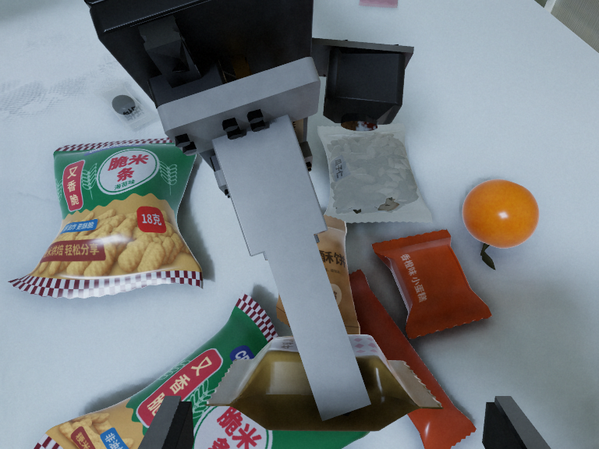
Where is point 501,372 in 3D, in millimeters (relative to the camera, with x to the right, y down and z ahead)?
(115, 84, 309)

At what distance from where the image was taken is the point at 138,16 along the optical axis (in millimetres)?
101

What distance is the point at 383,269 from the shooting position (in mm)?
347

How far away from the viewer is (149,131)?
16.47 inches

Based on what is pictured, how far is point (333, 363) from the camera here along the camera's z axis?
0.455 feet

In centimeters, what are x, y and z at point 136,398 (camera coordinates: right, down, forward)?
(-8.0, 8.5, 26.5)

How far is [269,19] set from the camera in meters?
0.117

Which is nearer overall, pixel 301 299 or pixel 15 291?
pixel 301 299

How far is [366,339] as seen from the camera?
0.548 feet

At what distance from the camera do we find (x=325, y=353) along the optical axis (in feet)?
0.455

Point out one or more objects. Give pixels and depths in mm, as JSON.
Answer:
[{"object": "small translucent candy packet", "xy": [130, 115], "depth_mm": 413}, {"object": "orange mandarin", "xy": [488, 216], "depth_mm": 326}, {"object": "green cracker bag", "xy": [121, 213], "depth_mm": 320}, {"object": "orange snack packet", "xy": [430, 265], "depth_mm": 324}]

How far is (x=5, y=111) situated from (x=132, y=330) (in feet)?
0.758

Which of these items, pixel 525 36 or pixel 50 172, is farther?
pixel 525 36

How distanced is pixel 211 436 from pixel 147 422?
3.1 centimetres

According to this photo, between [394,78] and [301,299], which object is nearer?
[301,299]

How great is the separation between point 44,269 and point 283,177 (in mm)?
238

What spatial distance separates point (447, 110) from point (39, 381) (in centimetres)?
34.4

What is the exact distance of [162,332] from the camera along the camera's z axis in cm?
32.3
